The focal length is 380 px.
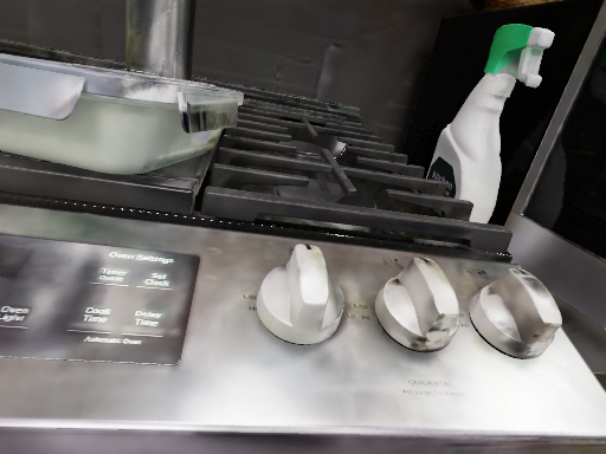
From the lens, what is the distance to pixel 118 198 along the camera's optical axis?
0.857ft

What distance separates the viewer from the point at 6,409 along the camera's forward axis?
0.158 metres

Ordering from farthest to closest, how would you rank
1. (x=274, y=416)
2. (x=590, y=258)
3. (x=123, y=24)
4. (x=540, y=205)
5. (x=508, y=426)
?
(x=123, y=24) > (x=540, y=205) > (x=590, y=258) > (x=508, y=426) > (x=274, y=416)

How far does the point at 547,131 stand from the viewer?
1.376ft

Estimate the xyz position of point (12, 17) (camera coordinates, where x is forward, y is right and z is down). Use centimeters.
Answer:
(67.3, -51.6, -37.3)

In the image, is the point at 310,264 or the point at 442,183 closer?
the point at 310,264

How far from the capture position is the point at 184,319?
0.207 m

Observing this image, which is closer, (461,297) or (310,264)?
(310,264)

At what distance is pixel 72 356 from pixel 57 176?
130 millimetres

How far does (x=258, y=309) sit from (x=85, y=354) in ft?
0.286

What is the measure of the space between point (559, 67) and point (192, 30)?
0.418 meters

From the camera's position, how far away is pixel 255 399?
0.603 feet

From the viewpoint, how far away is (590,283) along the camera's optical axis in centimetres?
36.8

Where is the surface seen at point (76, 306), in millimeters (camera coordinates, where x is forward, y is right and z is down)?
(199, -119, 42)

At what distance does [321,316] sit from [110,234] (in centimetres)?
14.7

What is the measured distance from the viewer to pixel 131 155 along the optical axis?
0.250 meters

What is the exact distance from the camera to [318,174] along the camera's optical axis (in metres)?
0.585
